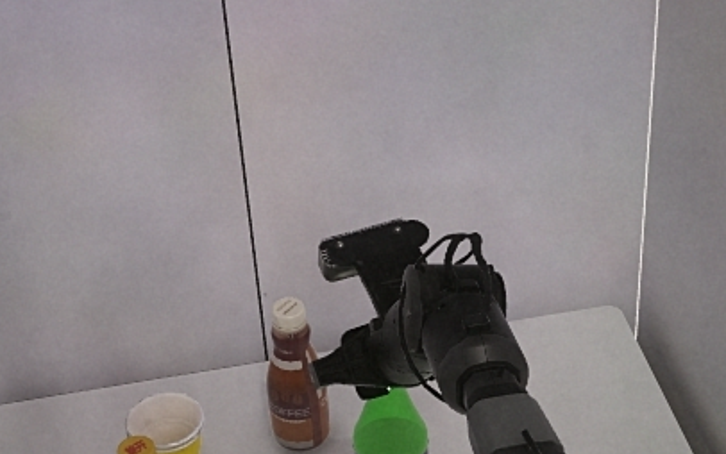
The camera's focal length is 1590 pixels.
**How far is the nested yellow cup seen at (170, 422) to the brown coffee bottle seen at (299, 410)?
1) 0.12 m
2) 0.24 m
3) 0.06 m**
1) 0.12 m

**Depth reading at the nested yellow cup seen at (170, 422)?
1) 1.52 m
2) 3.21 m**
1) 1.52 m

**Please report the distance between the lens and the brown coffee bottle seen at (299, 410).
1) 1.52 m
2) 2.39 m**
1) 1.52 m

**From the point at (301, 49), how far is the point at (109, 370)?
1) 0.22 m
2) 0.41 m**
2) 0.41 m

